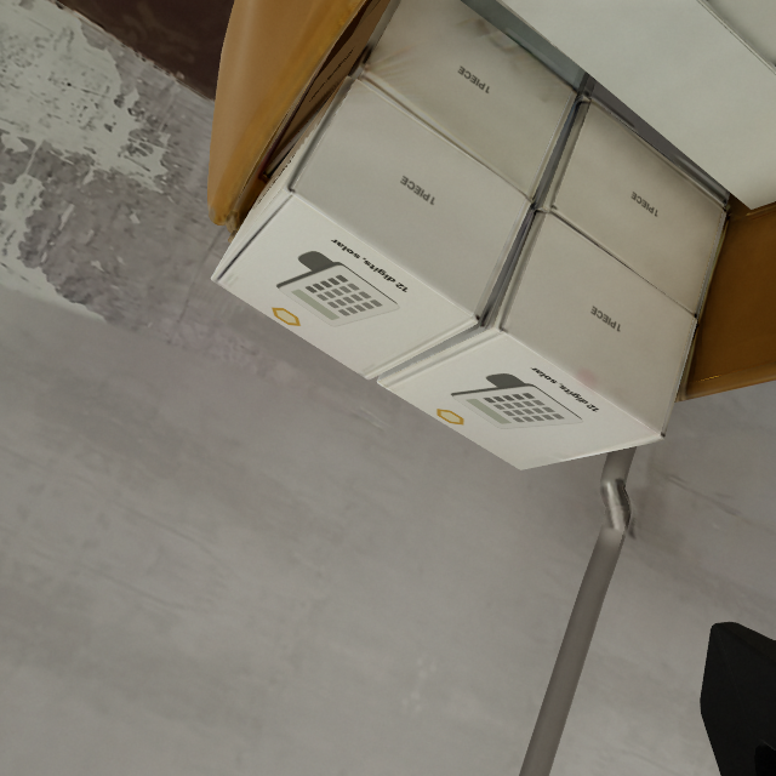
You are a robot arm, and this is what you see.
Is the white box at (388,226) leftwards compared to the claw? (yes/no)
No.
Is pixel (431,321) leftwards compared to the claw? (yes/no)
No.
Is pixel (677,34) leftwards compared to the claw? (yes/no)
No.
Is pixel (374,78) leftwards compared to the claw? (yes/no)
No.
In the wrist image, what vertical offset does pixel (677,34) have from the end effector's pointing axis?
61 mm up relative to the gripper axis.
Along the gripper frame's vertical axis, how far is pixel (374,78) from where the gripper points?
Shift 38 mm up to line up.
if the hand moves 200 mm straight ahead, does it still fall short of the white box at (388,226)
(yes/no)
Yes.
